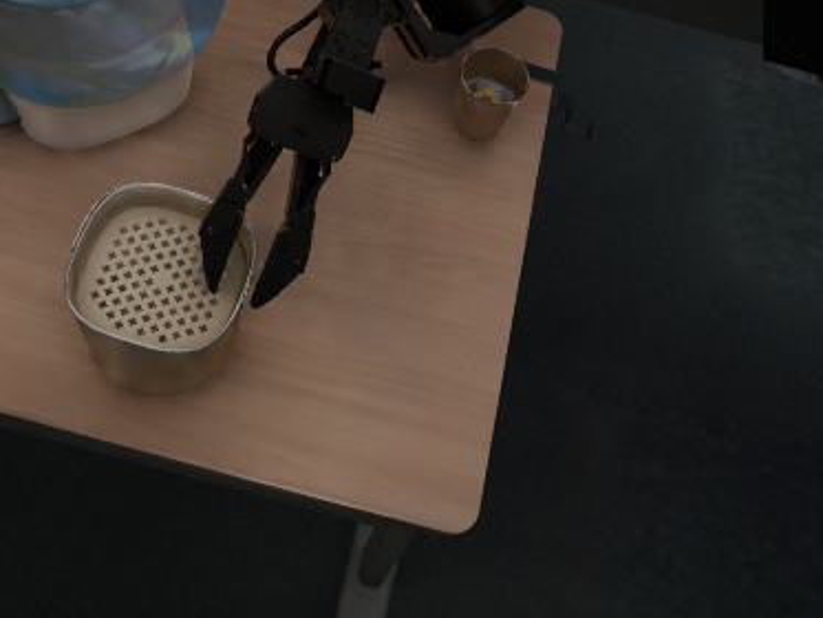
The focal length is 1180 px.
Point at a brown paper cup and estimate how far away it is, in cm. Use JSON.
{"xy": [508, 69], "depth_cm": 118.4}
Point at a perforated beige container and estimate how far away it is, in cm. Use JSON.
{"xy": [82, 283], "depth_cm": 96.5}
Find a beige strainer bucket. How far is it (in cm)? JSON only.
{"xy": [151, 380], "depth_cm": 99.2}
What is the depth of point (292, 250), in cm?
95.8
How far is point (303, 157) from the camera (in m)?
0.952
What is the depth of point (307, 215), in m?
0.958
